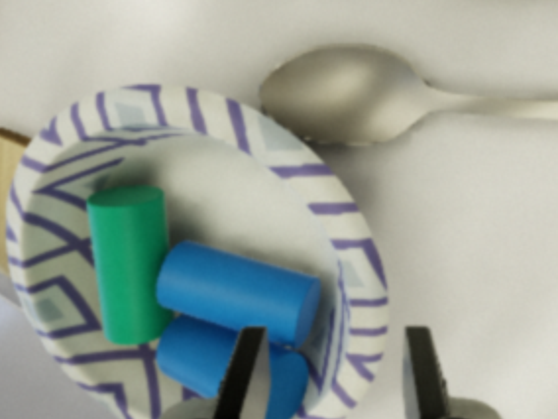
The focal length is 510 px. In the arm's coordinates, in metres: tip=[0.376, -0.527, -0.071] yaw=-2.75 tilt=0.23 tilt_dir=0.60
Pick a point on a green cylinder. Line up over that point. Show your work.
Green cylinder: at (126, 225)
Where the gripper would land: (356, 304)
Error right in the image ≈ -0.090 m
Error up in the image ≈ 0.015 m
Image right, in the arm's axes = (cos(yaw), sin(yaw)) = (cos(-2.75), sin(-2.75)) = (-0.924, -0.382)
Image up, in the arm's axes = (-sin(yaw), cos(yaw)) = (0.382, -0.924)
Move = error right × image right + error up × image up = -0.090 × (-0.924, -0.382) + 0.015 × (0.382, -0.924) = (0.089, 0.021) m
Target = tip + move = (0.376, -0.527) + (0.089, 0.021) = (0.465, -0.506) m
Distance to move = √(0.089² + 0.021²) = 0.091 m
Lined up before the move (within 0.02 m)? 0.091 ≥ 0.02, so no
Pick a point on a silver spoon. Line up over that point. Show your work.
Silver spoon: at (295, 93)
Where the gripper would land: (356, 304)
Error right in the image ≈ -0.029 m
Error up in the image ≈ 0.064 m
Image right, in the arm's axes = (cos(yaw), sin(yaw)) = (cos(-2.75), sin(-2.75)) = (-0.924, -0.382)
Image up, in the arm's axes = (-sin(yaw), cos(yaw)) = (0.382, -0.924)
Move = error right × image right + error up × image up = -0.029 × (-0.924, -0.382) + 0.064 × (0.382, -0.924) = (0.051, -0.048) m
Target = tip + move = (0.376, -0.527) + (0.051, -0.048) = (0.427, -0.575) m
Distance to move = √(0.051² + (-0.048)²) = 0.070 m
Lined up before the move (within 0.02 m)? 0.070 ≥ 0.02, so no
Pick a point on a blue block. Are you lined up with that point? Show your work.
Blue block: at (197, 274)
Where the gripper would land: (356, 304)
Error right in the image ≈ -0.066 m
Error up in the image ≈ -0.004 m
Image right, in the arm's axes = (cos(yaw), sin(yaw)) = (cos(-2.75), sin(-2.75)) = (-0.924, -0.382)
Image up, in the arm's axes = (-sin(yaw), cos(yaw)) = (0.382, -0.924)
Move = error right × image right + error up × image up = -0.066 × (-0.924, -0.382) + (-0.004) × (0.382, -0.924) = (0.059, 0.029) m
Target = tip + move = (0.376, -0.527) + (0.059, 0.029) = (0.435, -0.498) m
Distance to move = √(0.059² + 0.029²) = 0.066 m
Lined up (within 0.02 m)? 0.066 ≥ 0.02, so no
